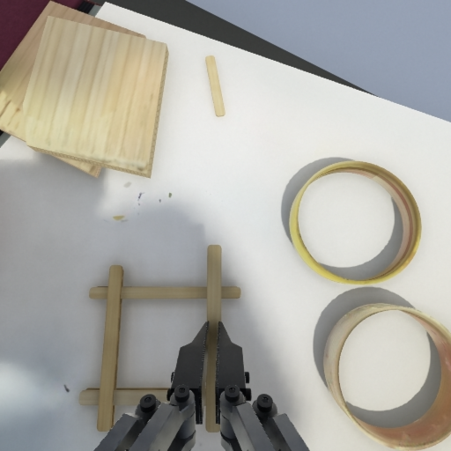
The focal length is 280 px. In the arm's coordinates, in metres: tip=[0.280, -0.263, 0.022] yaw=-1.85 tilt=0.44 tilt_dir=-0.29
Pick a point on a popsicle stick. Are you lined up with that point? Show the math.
Popsicle stick: pixel (189, 291)
Where the gripper would land: (215, 316)
Error right in the image ~ -0.019 m
Error up in the image ~ 0.019 m
Image right, in the arm's axes = (cos(yaw), sin(yaw)) = (cos(-1.85), sin(-1.85)) = (-0.276, -0.961)
Image up, in the arm's axes = (-sin(yaw), cos(yaw)) = (0.961, -0.276)
Move = error right * image right + error up * image up = -0.019 * (-0.276, -0.961) + 0.019 * (0.961, -0.276) = (0.024, 0.013) m
Goal = tip + move = (0.280, -0.263) + (0.024, 0.013) = (0.304, -0.250) m
Distance to move = sqrt(0.024**2 + 0.013**2) = 0.027 m
Lined up (within 0.02 m)? 0.027 >= 0.02, so no
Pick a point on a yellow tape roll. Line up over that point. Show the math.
Yellow tape roll: pixel (366, 170)
Where the gripper would land: (215, 316)
Error right in the image ~ 0.122 m
Error up in the image ~ 0.113 m
Image right, in the arm's axes = (cos(yaw), sin(yaw)) = (cos(-1.85), sin(-1.85)) = (-0.276, -0.961)
Image up, in the arm's axes = (-sin(yaw), cos(yaw)) = (0.961, -0.276)
Move = error right * image right + error up * image up = 0.122 * (-0.276, -0.961) + 0.113 * (0.961, -0.276) = (0.075, -0.148) m
Goal = tip + move = (0.280, -0.263) + (0.075, -0.148) = (0.355, -0.411) m
Distance to move = sqrt(0.075**2 + (-0.148)**2) = 0.166 m
Already lined up (within 0.02 m)? 0.166 >= 0.02, so no
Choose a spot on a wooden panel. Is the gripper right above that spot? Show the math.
Wooden panel: pixel (85, 84)
Where the gripper would land: (215, 316)
Error right in the image ~ -0.106 m
Error up in the image ~ 0.185 m
Image right, in the arm's axes = (cos(yaw), sin(yaw)) = (cos(-1.85), sin(-1.85)) = (-0.276, -0.961)
Image up, in the arm's axes = (-sin(yaw), cos(yaw)) = (0.961, -0.276)
Move = error right * image right + error up * image up = -0.106 * (-0.276, -0.961) + 0.185 * (0.961, -0.276) = (0.207, 0.051) m
Goal = tip + move = (0.280, -0.263) + (0.207, 0.051) = (0.487, -0.212) m
Distance to move = sqrt(0.207**2 + 0.051**2) = 0.213 m
Lined up (within 0.02 m)? 0.213 >= 0.02, so no
